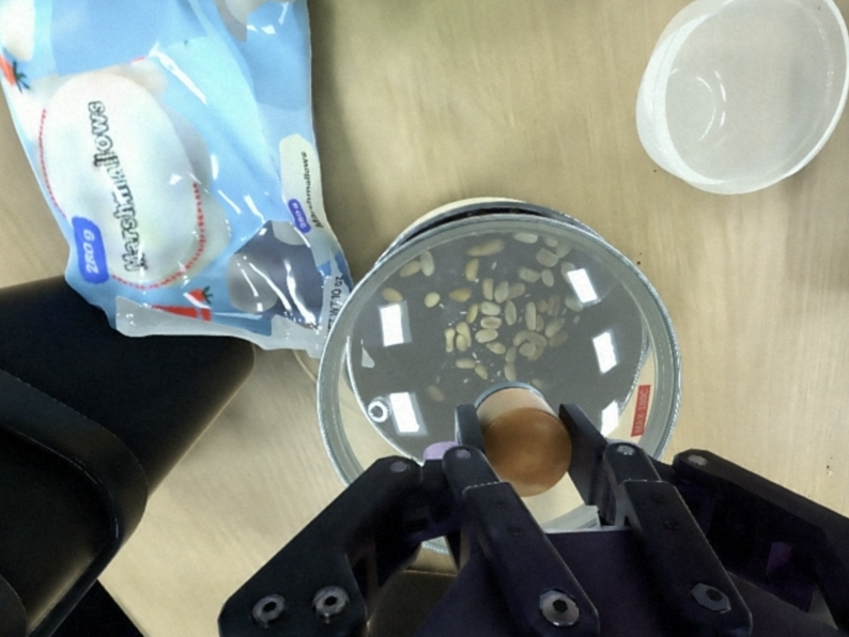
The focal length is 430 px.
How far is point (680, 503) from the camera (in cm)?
9.3
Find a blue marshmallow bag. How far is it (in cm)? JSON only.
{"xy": [111, 138], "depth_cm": 18.9}
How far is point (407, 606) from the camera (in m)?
0.351
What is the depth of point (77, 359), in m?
0.179
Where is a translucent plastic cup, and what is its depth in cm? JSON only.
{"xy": [756, 63], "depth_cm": 23.6}
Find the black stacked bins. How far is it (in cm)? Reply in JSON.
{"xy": [127, 401], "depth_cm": 18.1}
